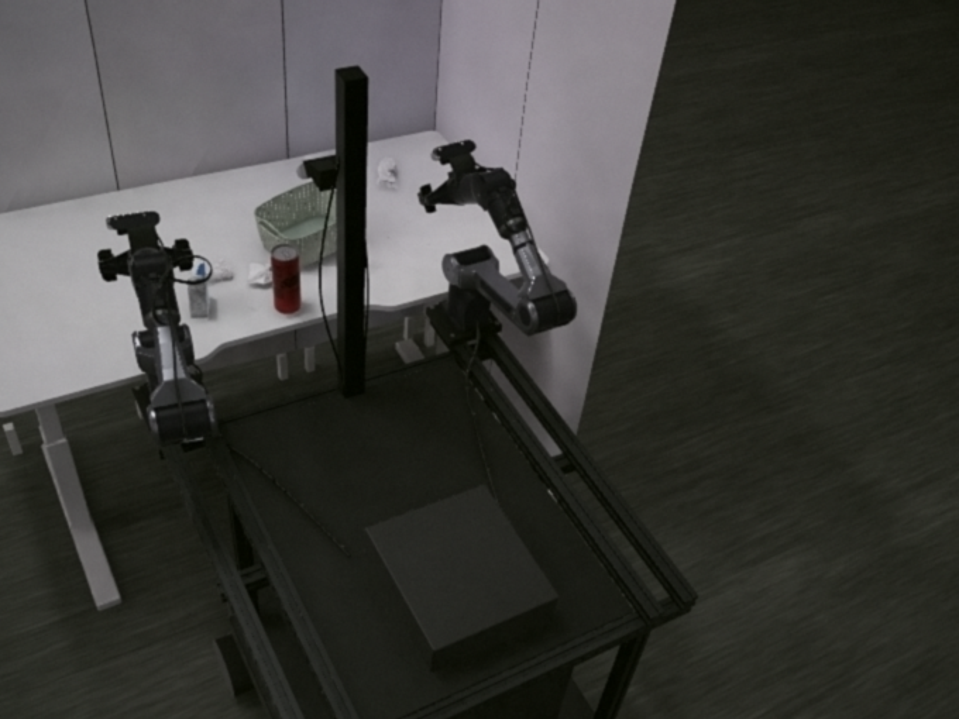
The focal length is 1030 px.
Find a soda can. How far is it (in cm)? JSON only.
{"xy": [282, 284], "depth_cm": 206.5}
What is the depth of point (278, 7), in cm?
223.8
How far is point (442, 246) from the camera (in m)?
2.356
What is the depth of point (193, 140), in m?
2.355
